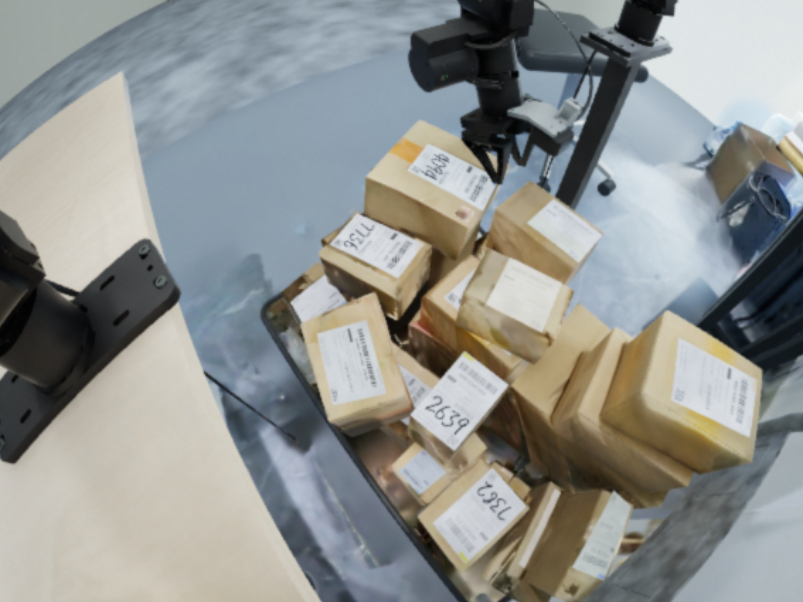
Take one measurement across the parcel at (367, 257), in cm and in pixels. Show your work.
Actual span: about 16.5 cm
Edges: (331, 238), (421, 287)
Span in the image = sqrt((421 - 331)^2 + (287 - 238)^2) = 102 px
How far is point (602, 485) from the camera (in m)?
0.56
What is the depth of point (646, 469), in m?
0.42
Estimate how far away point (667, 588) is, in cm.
30.7
